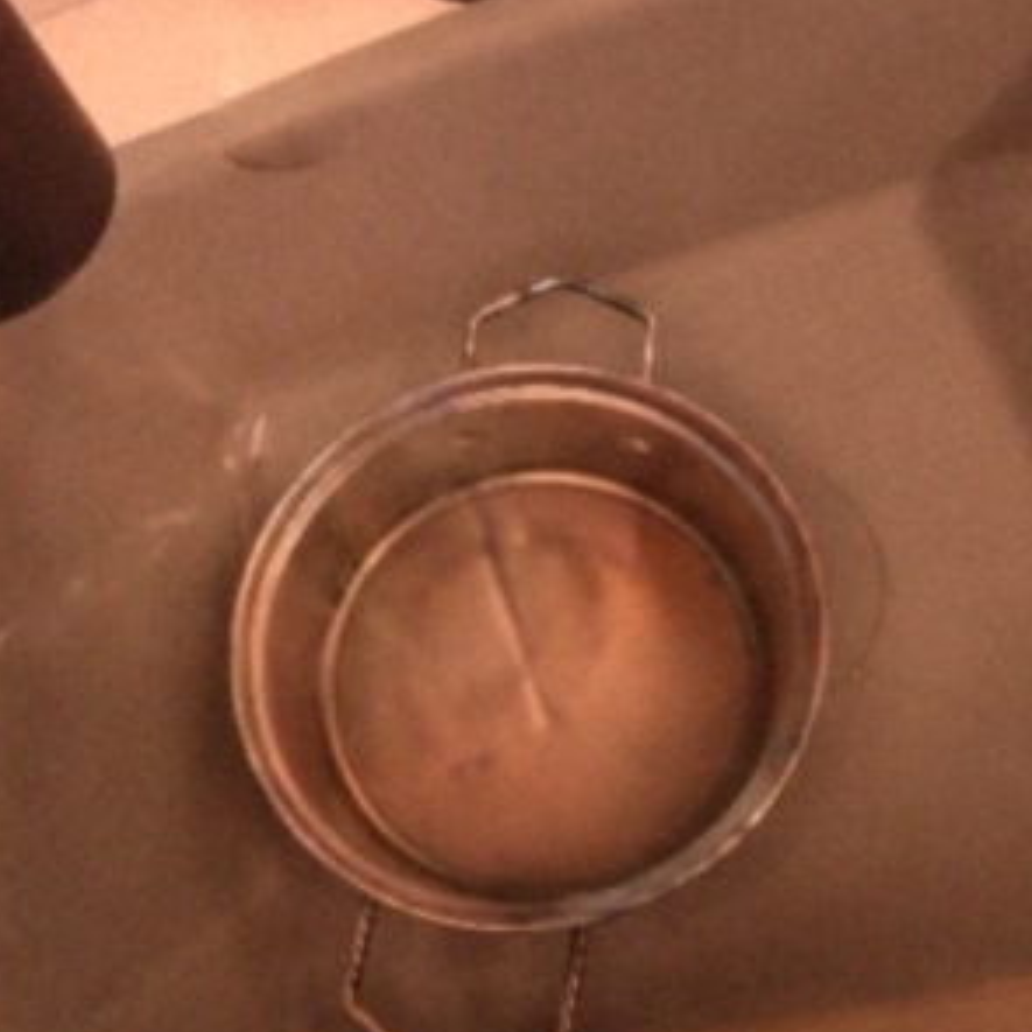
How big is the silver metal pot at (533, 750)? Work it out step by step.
Real size: about 9.9 cm
Edge pixels: (321, 862), (765, 462)
Size in pixels = sqrt((765 - 321)^2 + (862 - 462)^2) = 598 px
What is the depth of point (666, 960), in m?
0.178
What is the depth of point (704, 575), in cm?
19.9
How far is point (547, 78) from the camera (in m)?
0.179
